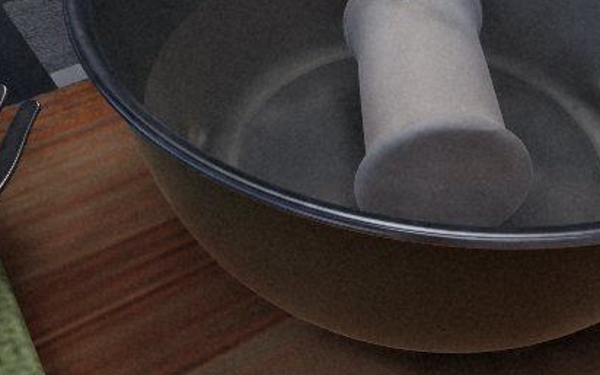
The white salt shaker at <433, 37> appears at a camera distance of 13.6cm.
Straight-line distance, the spot at <401, 108> to the white salt shaker at <433, 37>: 1.9cm.
Comparing how far the spot at <527, 319> and the spot at <194, 244> are from the camera, the nearer is the spot at <527, 319>.
